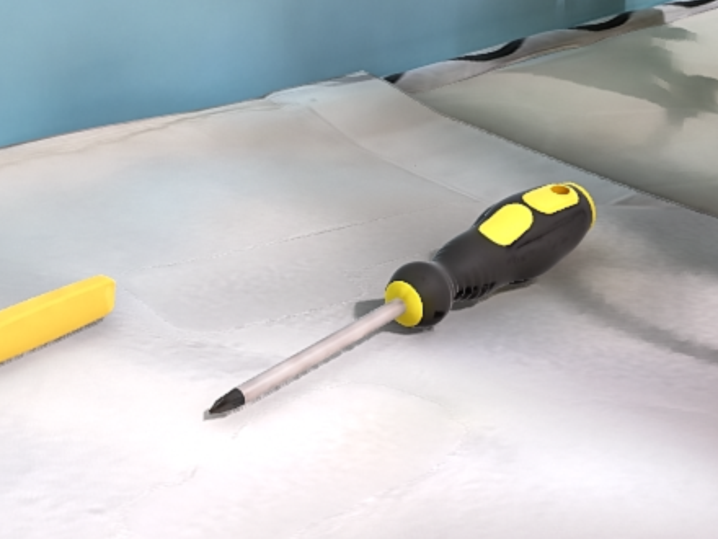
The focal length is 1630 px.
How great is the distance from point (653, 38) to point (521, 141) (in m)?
0.24

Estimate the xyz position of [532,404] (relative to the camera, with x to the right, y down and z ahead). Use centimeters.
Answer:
(5.8, 4.5, 53.9)

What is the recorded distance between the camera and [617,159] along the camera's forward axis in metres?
0.78

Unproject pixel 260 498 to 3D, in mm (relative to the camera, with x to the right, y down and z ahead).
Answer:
(-29, 67, 479)

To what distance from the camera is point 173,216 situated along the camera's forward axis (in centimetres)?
67.0

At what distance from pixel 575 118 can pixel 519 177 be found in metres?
0.10

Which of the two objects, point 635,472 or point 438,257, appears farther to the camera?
point 438,257

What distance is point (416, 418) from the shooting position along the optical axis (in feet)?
1.74

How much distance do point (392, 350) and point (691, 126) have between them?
314 millimetres

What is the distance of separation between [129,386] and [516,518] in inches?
5.70

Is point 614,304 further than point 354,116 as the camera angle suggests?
No

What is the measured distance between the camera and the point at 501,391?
549mm

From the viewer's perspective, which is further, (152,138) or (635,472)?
(152,138)

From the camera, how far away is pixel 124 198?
2.223 feet

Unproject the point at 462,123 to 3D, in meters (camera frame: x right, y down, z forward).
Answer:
(0.051, -0.072, 0.799)

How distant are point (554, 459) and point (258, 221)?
8.49 inches

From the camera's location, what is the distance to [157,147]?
71.9cm

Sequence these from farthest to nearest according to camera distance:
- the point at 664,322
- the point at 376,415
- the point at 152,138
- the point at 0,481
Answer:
1. the point at 152,138
2. the point at 664,322
3. the point at 376,415
4. the point at 0,481

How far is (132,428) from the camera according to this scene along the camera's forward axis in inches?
20.16

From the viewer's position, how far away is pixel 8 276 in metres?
0.60

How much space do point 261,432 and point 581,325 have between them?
0.467 feet

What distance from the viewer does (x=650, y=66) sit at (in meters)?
0.93

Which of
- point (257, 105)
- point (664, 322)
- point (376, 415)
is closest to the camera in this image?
point (376, 415)
